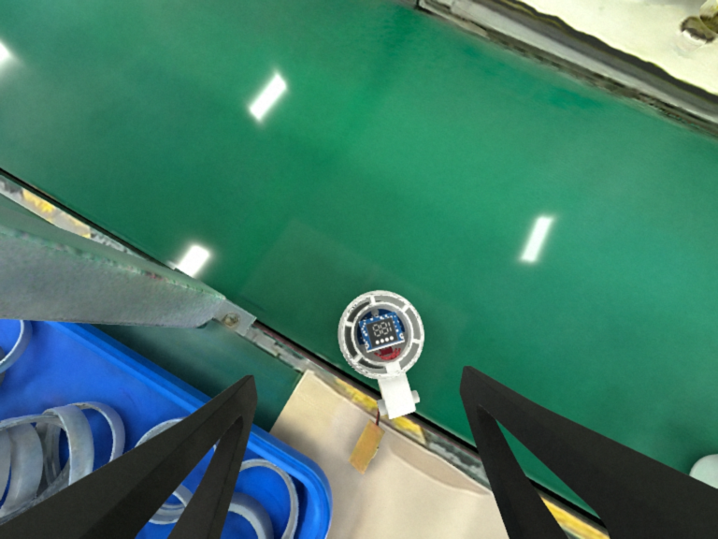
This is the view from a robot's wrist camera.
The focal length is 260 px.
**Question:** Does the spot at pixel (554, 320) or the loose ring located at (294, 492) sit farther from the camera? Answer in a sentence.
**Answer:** Depth comparison of the spot at pixel (554, 320) and the loose ring located at (294, 492): the farther is the spot at pixel (554, 320).

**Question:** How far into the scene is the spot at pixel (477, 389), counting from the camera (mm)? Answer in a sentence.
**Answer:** Relative to the camera, the spot at pixel (477, 389) sits at a depth of 97 mm.

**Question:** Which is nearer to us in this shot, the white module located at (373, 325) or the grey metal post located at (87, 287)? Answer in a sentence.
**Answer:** Weighing the white module located at (373, 325) against the grey metal post located at (87, 287) for camera distance, the nearer is the grey metal post.

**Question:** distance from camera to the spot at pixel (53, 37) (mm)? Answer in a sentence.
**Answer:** The scene depth at the spot at pixel (53, 37) is 282 mm.

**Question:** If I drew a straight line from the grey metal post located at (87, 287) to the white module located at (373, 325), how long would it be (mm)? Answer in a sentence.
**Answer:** The white module located at (373, 325) lies at a distance from the grey metal post located at (87, 287) of about 139 mm.

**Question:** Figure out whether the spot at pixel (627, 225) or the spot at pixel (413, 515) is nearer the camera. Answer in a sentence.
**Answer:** Between the spot at pixel (413, 515) and the spot at pixel (627, 225), the lens is nearest to the spot at pixel (413, 515).

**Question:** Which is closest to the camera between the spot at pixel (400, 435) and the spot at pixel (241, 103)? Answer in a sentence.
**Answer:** Comparing how far the spot at pixel (400, 435) and the spot at pixel (241, 103) are from the camera, the nearer is the spot at pixel (400, 435).

